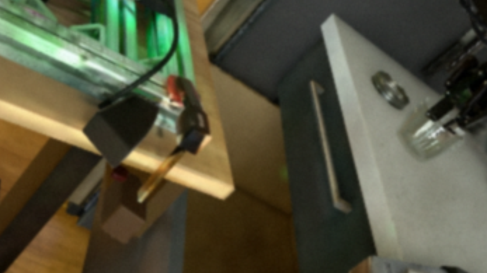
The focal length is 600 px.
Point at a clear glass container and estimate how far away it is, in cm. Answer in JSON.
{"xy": [418, 137], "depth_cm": 84.9}
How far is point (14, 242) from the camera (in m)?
1.060
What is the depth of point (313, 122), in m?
1.153
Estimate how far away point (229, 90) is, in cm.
134.0
